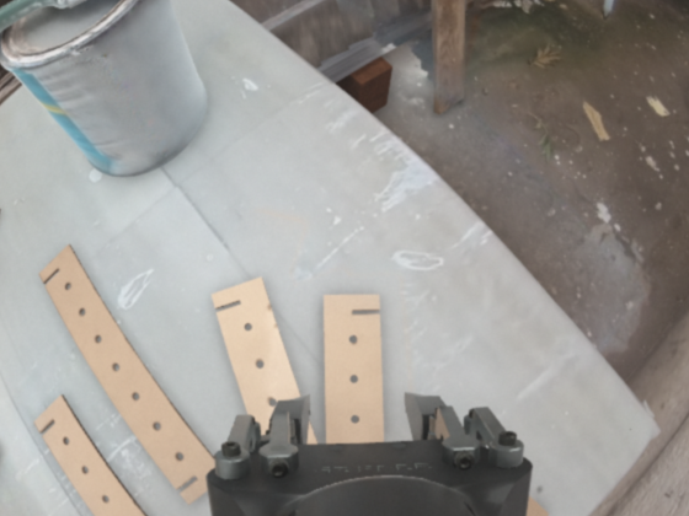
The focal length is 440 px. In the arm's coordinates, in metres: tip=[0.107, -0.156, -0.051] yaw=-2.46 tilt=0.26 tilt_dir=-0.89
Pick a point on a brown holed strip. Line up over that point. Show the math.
Brown holed strip: at (110, 483)
Spot straight below the gripper: (354, 398)
Error right in the picture ≈ -0.161 m
Error up in the picture ≈ -0.061 m
Picture right, in the arm's axes = (cos(yaw), sin(yaw)) = (cos(-2.46), sin(-2.46)) = (-0.777, -0.630)
Picture up, in the arm's axes = (-sin(yaw), cos(yaw)) = (0.630, -0.777)
Move = error right × picture right + error up × picture up = -0.161 × (-0.777, -0.630) + (-0.061) × (0.630, -0.777) = (0.087, 0.149) m
Target = tip + move = (0.107, -0.156) + (0.087, 0.149) = (0.194, -0.007) m
Distance to move = √(0.087² + 0.149²) = 0.173 m
Lined up before the move (within 0.02 m)? 0.173 ≥ 0.02, so no
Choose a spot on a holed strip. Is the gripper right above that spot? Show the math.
Holed strip: at (350, 363)
Spot straight below the gripper: (354, 398)
Error right in the picture ≈ -0.002 m
Error up in the picture ≈ 0.021 m
Picture right, in the arm's axes = (cos(yaw), sin(yaw)) = (cos(-2.46), sin(-2.46)) = (-0.777, -0.630)
Picture up, in the arm's axes = (-sin(yaw), cos(yaw)) = (0.630, -0.777)
Move = error right × picture right + error up × picture up = -0.002 × (-0.777, -0.630) + 0.021 × (0.630, -0.777) = (0.015, -0.015) m
Target = tip + move = (0.107, -0.156) + (0.015, -0.015) = (0.122, -0.171) m
Distance to move = √(0.015² + (-0.015)²) = 0.021 m
Lined up (within 0.02 m)? 0.021 ≥ 0.02, so no
